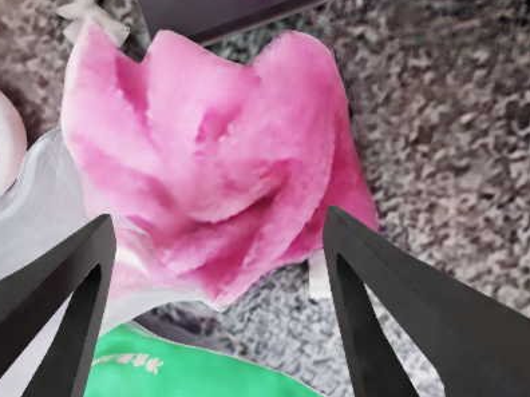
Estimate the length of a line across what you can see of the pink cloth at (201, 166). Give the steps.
Actual span: about 16.9 cm
Edge pixels: (76, 160), (362, 176)
Span in pixels = sqrt((362 - 76)^2 + (176 - 160)^2) = 286 px
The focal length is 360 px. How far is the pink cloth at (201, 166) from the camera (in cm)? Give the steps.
Depth = focal length * actual span / span in pixels = 360 * 16.9 / 286 = 21.3 cm
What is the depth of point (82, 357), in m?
0.091
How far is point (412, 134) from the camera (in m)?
0.224
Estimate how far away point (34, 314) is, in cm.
6.9
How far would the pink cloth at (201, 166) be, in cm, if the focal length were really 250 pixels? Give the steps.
Depth = focal length * actual span / span in pixels = 250 * 16.9 / 286 = 14.8 cm
